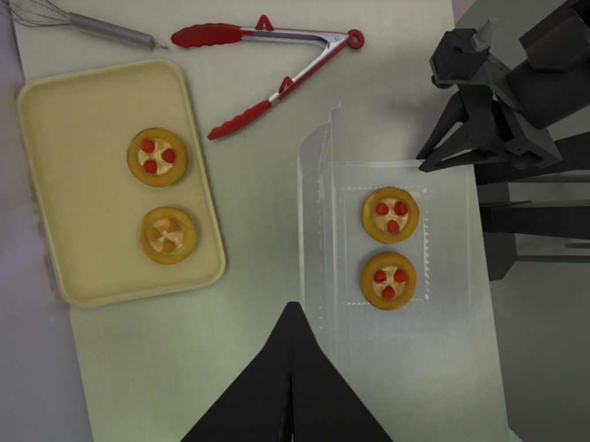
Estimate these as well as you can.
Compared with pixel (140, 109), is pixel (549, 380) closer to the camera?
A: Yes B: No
B
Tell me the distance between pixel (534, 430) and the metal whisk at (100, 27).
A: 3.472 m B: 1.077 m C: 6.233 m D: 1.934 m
D
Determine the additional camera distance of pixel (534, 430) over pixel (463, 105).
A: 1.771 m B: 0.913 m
B
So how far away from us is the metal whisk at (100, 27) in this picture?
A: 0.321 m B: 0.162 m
A
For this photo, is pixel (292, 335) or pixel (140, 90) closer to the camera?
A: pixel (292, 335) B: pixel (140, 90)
A
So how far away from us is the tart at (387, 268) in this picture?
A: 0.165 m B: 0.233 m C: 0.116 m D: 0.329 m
D
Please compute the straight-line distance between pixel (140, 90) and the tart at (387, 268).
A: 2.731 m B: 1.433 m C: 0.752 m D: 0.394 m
D
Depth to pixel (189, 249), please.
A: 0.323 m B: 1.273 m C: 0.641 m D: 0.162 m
A
